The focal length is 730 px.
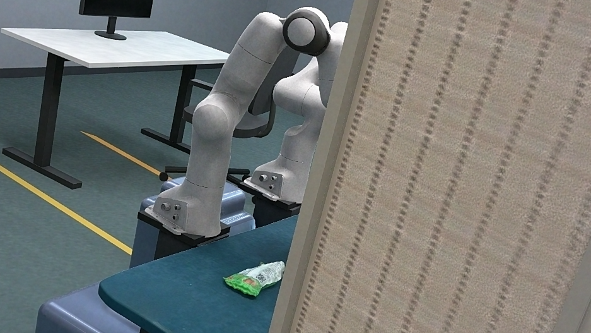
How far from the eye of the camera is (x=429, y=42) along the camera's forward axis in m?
1.11

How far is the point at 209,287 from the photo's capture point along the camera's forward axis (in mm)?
1773

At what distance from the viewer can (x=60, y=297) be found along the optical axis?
94.64 inches

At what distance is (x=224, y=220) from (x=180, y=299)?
0.64 meters

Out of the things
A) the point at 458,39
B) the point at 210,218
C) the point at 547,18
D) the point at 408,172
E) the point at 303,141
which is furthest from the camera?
the point at 303,141

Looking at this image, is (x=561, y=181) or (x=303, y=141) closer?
(x=561, y=181)

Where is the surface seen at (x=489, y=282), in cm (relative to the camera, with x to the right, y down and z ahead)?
(28.4, 16.9, 107.9)

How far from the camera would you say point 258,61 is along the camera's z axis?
1.87m

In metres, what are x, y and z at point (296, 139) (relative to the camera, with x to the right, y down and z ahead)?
(0.004, -0.086, 2.383)

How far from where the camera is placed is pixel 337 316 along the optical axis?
126.5cm

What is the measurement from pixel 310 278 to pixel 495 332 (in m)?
0.35

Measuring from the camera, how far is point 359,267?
122.6 centimetres

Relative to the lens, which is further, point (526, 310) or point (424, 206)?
point (424, 206)

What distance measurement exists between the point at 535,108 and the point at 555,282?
241 millimetres

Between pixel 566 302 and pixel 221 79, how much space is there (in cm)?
118.2

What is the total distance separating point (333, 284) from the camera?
1264mm

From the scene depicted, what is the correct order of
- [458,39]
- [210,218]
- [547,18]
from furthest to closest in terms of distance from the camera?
[210,218] → [458,39] → [547,18]

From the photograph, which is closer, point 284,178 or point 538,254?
point 538,254

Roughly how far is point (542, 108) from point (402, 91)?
0.22m

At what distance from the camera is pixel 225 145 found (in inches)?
75.98

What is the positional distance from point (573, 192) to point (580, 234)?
0.06 m

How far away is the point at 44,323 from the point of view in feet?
7.67

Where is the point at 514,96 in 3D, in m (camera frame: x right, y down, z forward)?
(0.308, -0.097, 1.035)
